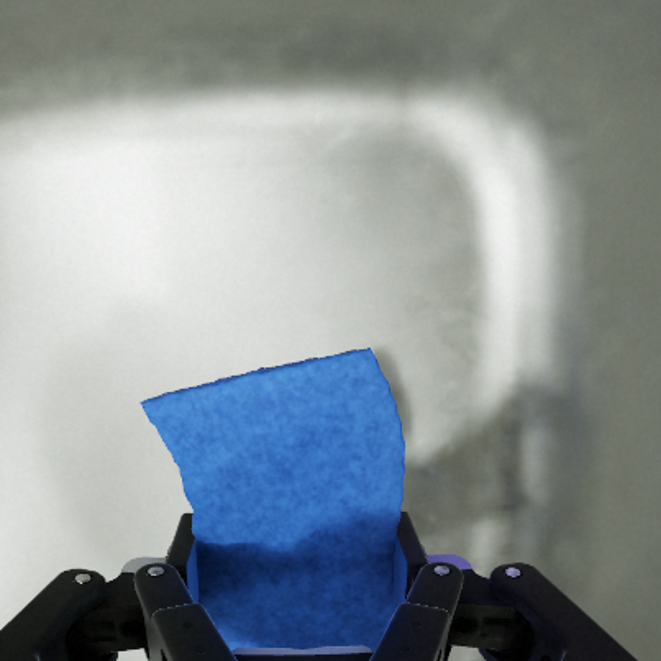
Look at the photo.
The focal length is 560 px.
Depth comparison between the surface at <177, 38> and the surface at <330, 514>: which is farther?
The surface at <177, 38>.
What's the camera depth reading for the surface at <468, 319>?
238 millimetres.
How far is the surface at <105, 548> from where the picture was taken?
236 millimetres.
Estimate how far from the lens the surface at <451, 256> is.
236 millimetres.
